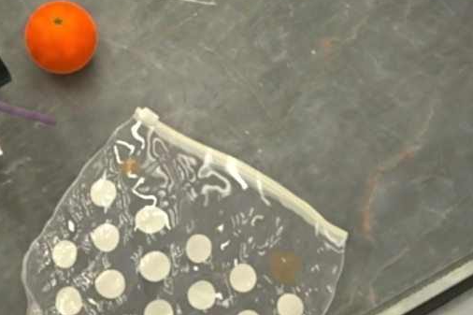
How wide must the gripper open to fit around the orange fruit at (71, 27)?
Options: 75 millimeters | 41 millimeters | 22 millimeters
75 millimeters
